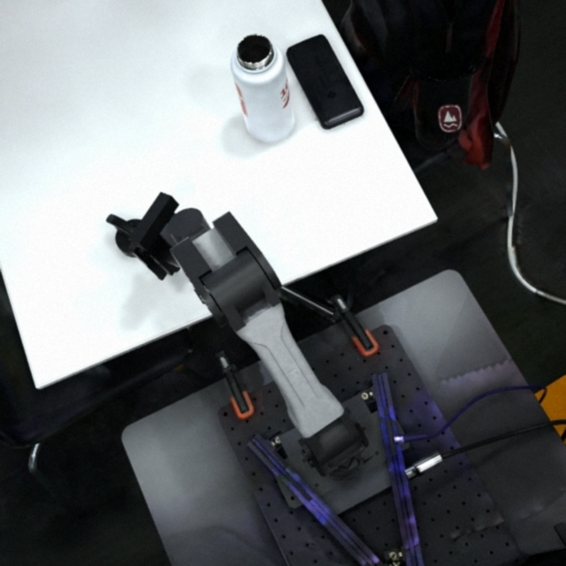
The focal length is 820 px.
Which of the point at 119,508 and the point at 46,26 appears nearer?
the point at 46,26

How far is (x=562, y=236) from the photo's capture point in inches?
85.87

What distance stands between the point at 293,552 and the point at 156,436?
0.901 feet

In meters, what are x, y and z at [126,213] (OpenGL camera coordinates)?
(-0.288, 0.128, -1.517)

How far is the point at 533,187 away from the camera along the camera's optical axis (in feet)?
7.34

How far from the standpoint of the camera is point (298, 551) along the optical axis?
1189 millimetres

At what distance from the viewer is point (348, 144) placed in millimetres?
1517

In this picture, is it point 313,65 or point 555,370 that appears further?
point 555,370

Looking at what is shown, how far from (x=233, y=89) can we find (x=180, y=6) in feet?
0.76

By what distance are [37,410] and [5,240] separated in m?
0.37

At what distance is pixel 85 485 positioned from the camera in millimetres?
2077

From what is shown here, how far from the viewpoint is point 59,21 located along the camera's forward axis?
168.3cm

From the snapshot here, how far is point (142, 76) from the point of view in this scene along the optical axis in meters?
1.62

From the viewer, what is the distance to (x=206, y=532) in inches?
48.11

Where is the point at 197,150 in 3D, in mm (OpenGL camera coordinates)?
(-161, 249, -1546)

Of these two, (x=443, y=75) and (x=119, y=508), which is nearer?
(x=443, y=75)

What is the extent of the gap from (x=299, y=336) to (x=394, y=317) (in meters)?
0.86

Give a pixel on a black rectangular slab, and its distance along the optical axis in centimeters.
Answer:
[329,77], 154.7 centimeters

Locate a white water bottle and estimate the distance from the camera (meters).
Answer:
(270, 113), 1.438 meters
